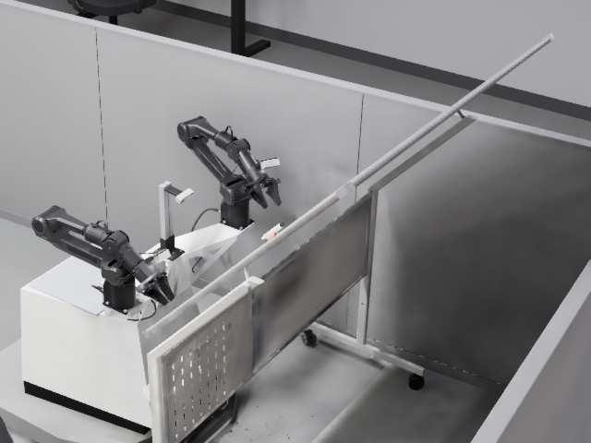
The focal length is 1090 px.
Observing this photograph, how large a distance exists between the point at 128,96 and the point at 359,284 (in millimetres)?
1213

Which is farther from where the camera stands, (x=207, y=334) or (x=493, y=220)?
(x=493, y=220)

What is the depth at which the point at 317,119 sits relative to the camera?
4.03 metres

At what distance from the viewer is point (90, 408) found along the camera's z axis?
3.80m

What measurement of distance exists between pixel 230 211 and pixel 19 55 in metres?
1.53

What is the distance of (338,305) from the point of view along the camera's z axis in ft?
14.30

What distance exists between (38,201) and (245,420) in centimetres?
165.2

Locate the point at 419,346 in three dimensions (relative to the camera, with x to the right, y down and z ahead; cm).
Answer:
(48.2, 48.6, 424.1)

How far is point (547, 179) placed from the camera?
11.994 feet

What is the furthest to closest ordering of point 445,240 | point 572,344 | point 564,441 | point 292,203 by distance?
1. point 292,203
2. point 445,240
3. point 564,441
4. point 572,344

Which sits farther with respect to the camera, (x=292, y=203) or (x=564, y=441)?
(x=292, y=203)

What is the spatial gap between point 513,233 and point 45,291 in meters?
1.62

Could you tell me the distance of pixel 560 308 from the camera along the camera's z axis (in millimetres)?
2714

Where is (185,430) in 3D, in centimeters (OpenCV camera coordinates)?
(-33.0, 62.5, 326.2)

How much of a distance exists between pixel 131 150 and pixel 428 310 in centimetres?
141.7

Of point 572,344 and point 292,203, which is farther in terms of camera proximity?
point 292,203

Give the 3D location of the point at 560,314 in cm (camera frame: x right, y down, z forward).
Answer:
(65.2, 22.9, 269.3)

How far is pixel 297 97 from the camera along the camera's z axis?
4.03 meters

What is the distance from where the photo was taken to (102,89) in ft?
14.77

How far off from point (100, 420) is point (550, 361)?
1.80m

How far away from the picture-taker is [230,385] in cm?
341.8

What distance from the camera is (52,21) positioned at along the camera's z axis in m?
4.48

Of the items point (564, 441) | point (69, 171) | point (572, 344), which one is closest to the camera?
point (572, 344)
